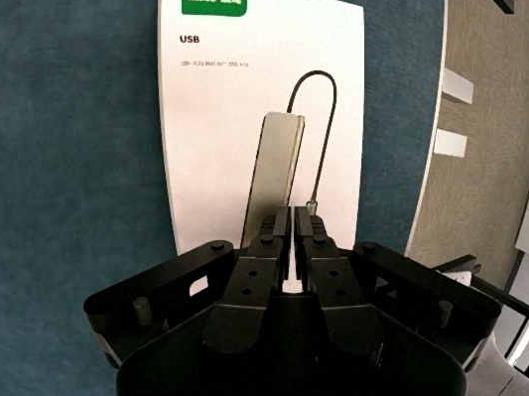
fingertip-to-pixel column 258, row 122 displacement: 0.02 m left; 0.05 m up; 0.01 m forward
wrist-cam gripper alignment to pixel column 321, row 74: 0.01 m right; 0.08 m up
camera range to pixel column 334, row 75: 0.15 m
pixel column 321, row 74 along-axis offset from the gripper tips: 0.02 m
pixel column 334, row 75 left or right of hand: right
